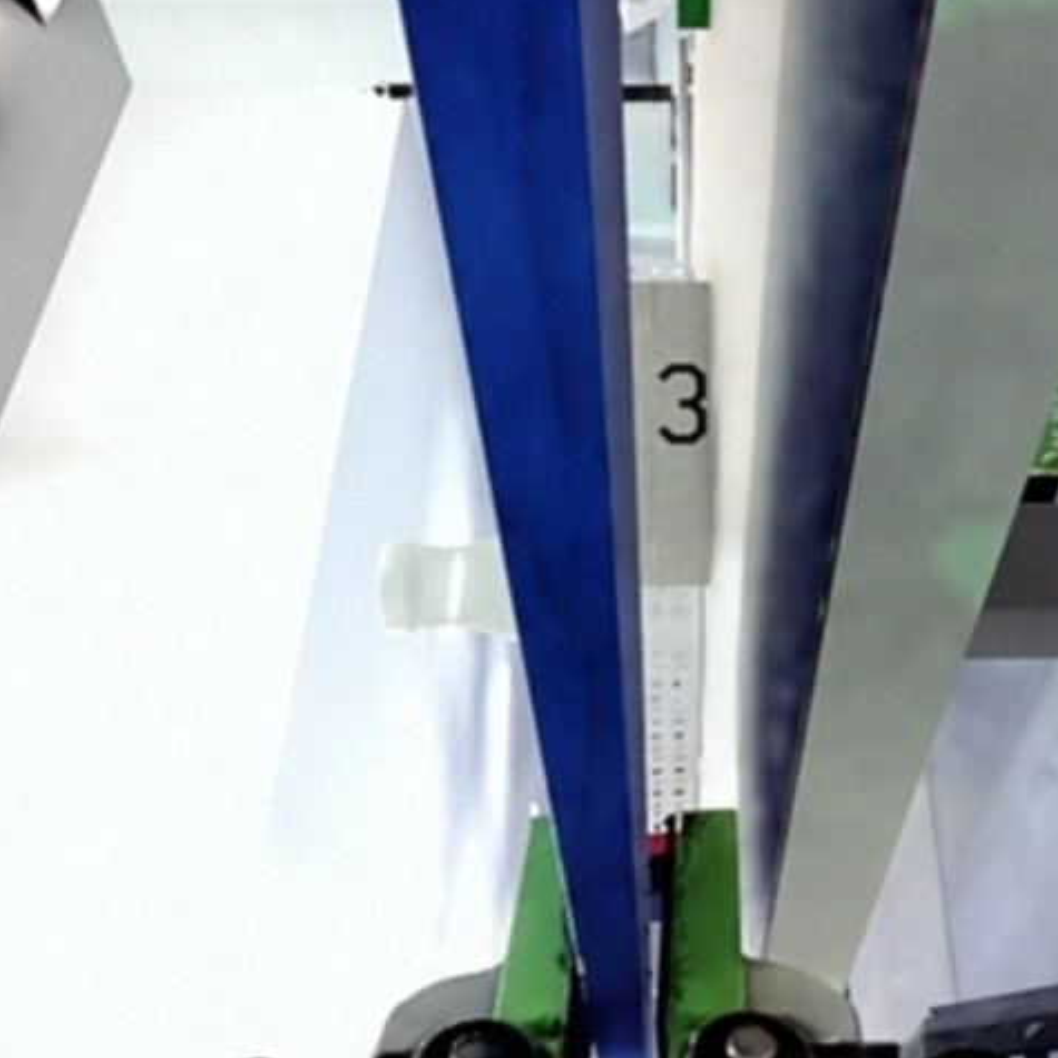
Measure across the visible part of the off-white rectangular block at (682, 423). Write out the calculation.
Physical span ≈ 11.6 cm
Endpoints: (681, 280), (684, 585)
Span in pixels = √((684 − 681)² + (585 − 280)²) = 305 px
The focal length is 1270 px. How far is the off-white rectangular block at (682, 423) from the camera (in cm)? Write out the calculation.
Distance from the camera = focal length × physical span / span in pixels = 1270 × 11.6 / 305 = 48.3 cm
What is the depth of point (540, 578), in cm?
6.9
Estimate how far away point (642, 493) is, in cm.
45.0
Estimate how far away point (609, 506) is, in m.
0.064
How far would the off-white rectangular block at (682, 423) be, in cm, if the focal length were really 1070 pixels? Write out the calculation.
Distance from the camera = focal length × physical span / span in pixels = 1070 × 11.6 / 305 = 40.7 cm
